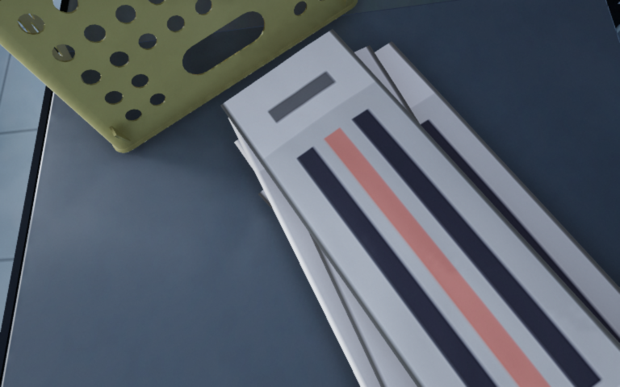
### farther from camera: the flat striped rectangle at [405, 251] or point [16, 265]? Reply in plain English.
Point [16, 265] is farther.

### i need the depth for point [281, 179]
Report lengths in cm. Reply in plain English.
It's about 15.5 centimeters away.

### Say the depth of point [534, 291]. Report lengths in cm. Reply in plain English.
Its depth is about 13.0 centimeters.

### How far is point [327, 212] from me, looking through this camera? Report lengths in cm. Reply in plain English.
14.7 centimeters, roughly.

